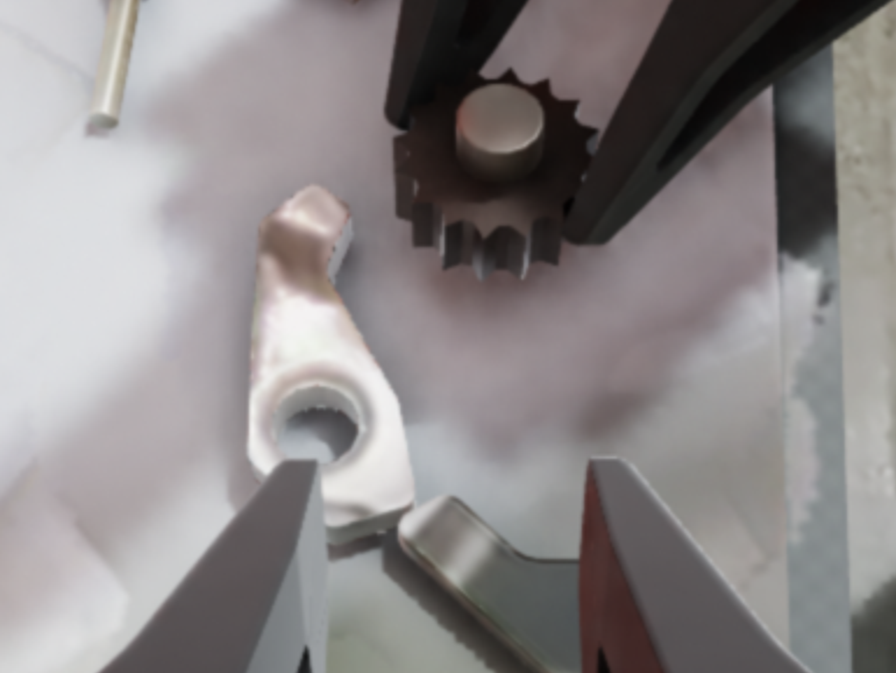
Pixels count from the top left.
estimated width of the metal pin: 0.013 m
